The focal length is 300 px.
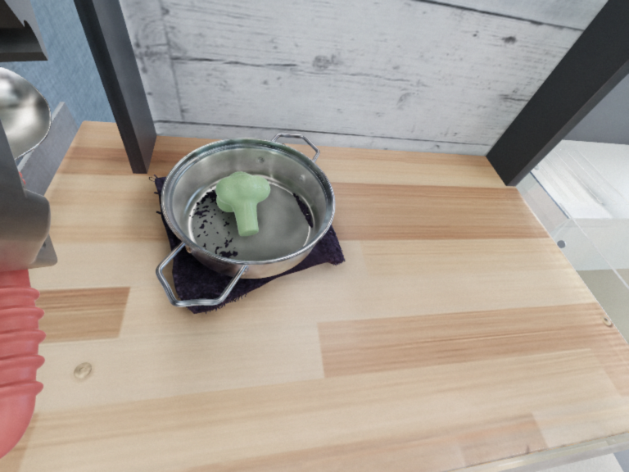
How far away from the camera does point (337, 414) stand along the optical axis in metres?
0.151

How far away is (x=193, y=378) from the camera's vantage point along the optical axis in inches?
5.88

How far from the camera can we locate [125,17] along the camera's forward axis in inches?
7.12

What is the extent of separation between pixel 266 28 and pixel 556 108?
0.237 m

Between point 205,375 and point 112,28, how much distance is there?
0.635 feet

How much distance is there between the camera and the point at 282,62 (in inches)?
8.41

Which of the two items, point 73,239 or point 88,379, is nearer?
point 88,379

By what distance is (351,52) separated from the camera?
214 millimetres

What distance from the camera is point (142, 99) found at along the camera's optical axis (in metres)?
0.213

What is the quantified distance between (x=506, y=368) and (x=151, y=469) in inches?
7.70

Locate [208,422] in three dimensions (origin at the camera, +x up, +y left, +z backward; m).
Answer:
(-0.088, 0.050, -0.140)

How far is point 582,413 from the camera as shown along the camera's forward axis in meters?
0.173

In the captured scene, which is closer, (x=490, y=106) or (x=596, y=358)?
(x=596, y=358)

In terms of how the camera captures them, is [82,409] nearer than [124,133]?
Yes

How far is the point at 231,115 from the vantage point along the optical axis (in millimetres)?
242

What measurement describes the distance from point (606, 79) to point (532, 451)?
24.7cm

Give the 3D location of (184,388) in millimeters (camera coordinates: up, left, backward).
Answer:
(-75, 64, -146)
